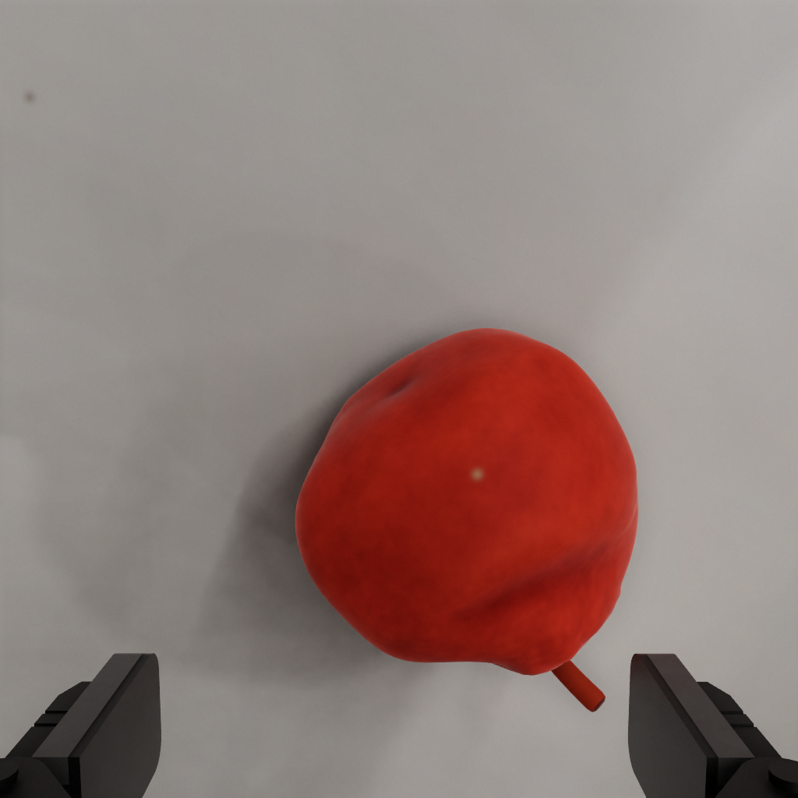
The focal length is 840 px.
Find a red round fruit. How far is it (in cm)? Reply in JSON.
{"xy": [403, 509], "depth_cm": 16.7}
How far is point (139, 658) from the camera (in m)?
0.145
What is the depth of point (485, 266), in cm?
23.2
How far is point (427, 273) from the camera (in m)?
0.232
